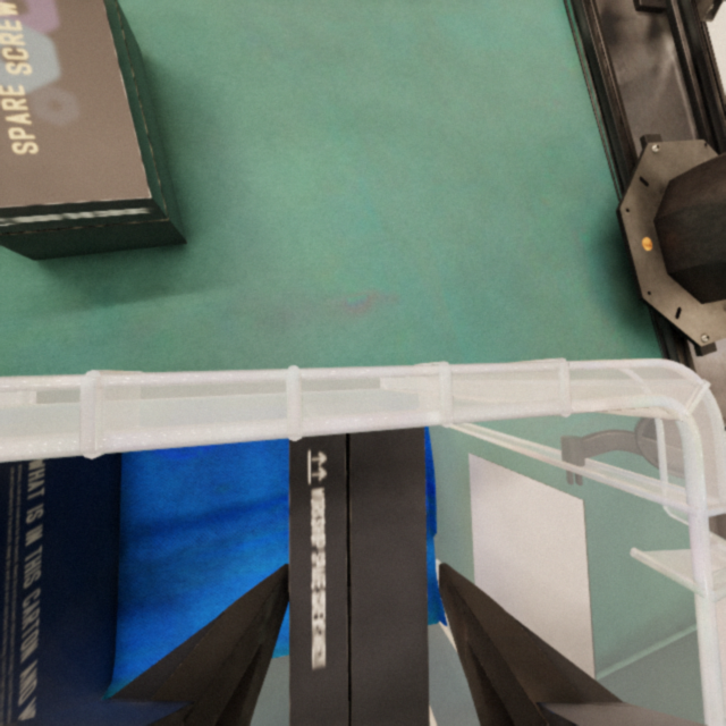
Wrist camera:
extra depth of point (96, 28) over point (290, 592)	5.0 cm.
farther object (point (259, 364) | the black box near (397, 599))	Point (259, 364).
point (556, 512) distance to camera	10.8 cm.
